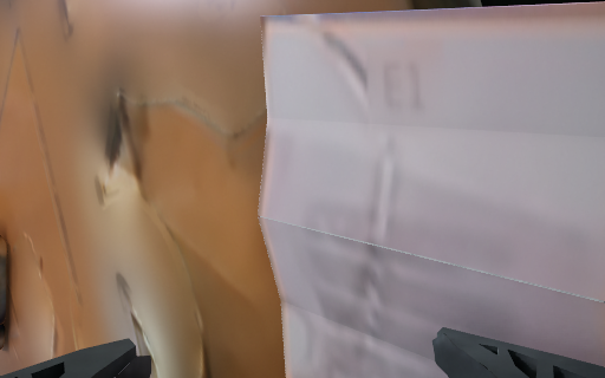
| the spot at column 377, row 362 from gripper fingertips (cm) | 4.0 |
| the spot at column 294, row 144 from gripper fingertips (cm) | 6.0 |
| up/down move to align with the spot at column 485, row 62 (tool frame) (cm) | up by 5.6 |
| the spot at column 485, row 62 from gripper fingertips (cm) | 6.8 |
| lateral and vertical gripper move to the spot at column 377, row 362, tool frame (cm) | right by 2.1 and down by 1.7 |
